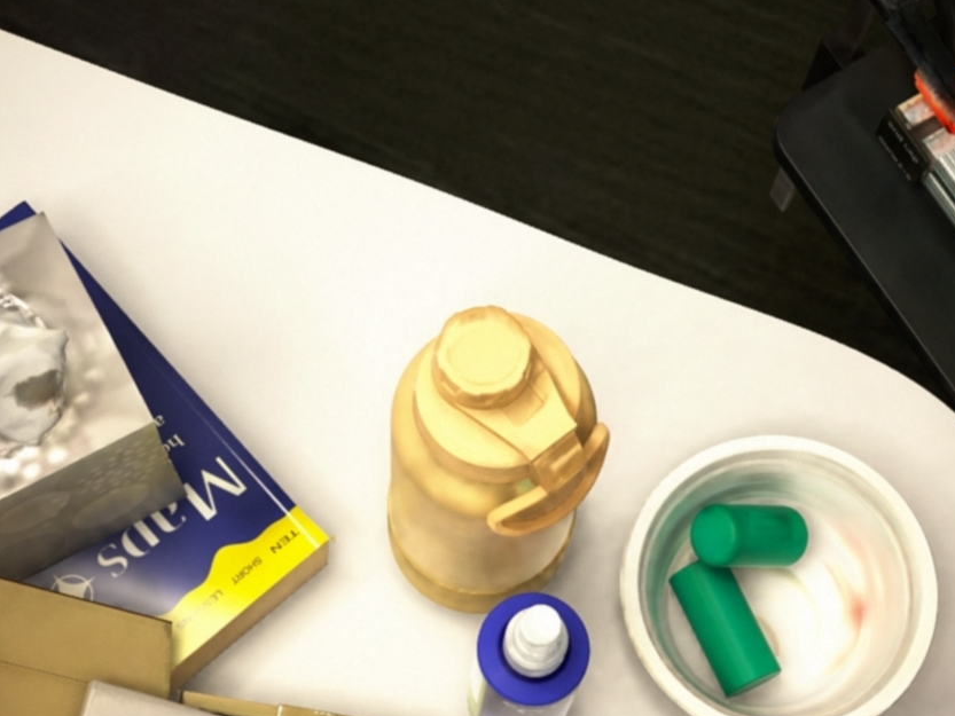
**Question:** What's the overall length of the green block at (725, 648) in cm? Return JSON.
**Answer:** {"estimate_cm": 6.9}

**Question:** Does a 1 centimetre opening suffice to grasp the green block at (725, 648) across its width? Return JSON.
**Answer:** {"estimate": false}

**Question:** Tell me the distance between the camera and the green block at (725, 648). [cm] Return JSON.
**Answer:** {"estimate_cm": 111.6}

